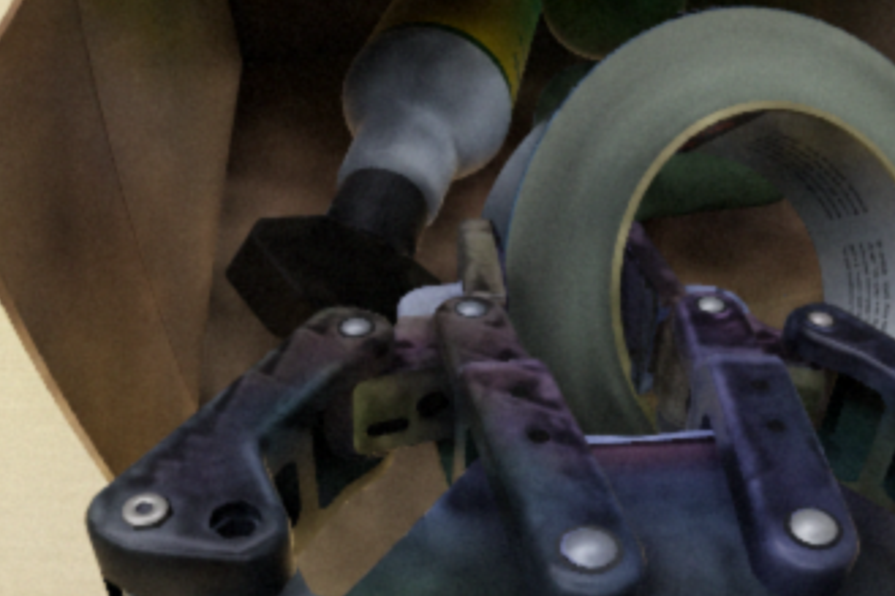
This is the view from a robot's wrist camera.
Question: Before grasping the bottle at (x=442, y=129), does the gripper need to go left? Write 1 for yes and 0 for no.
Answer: 1

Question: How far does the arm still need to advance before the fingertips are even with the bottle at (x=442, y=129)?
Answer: 10.7 cm

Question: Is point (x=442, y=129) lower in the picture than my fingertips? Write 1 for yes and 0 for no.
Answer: 0

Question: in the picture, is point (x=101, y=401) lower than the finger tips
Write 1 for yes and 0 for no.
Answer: 1

